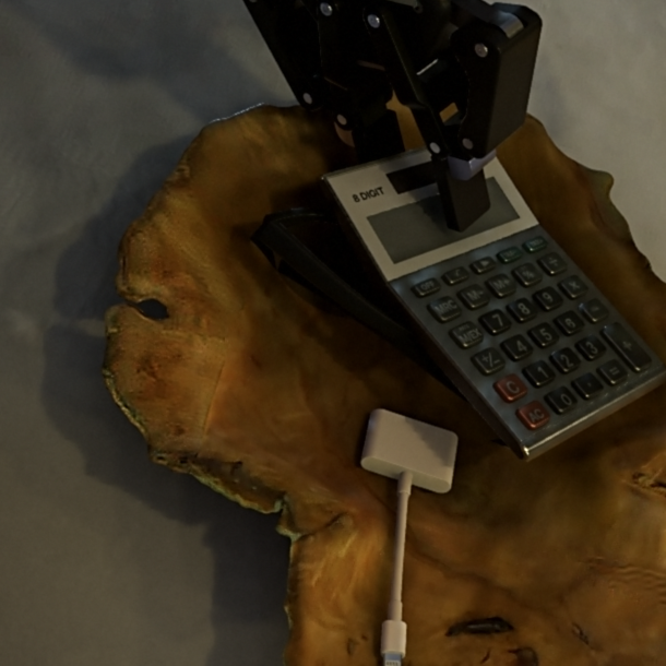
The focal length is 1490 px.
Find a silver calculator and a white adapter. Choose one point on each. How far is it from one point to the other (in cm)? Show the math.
Silver calculator: pixel (562, 366), depth: about 59.6 cm
White adapter: pixel (401, 458), depth: about 59.3 cm
Offset in the image plane: about 7.4 cm
Depth offset = 59.6 - 59.3 = 0.3 cm
Distance = sqrt(offset in the image plane^2 + depth offset^2) = sqrt(7.4^2 + 0.3^2) = 7.4 cm
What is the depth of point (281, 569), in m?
0.58
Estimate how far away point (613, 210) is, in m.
0.66
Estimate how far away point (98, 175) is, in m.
0.65
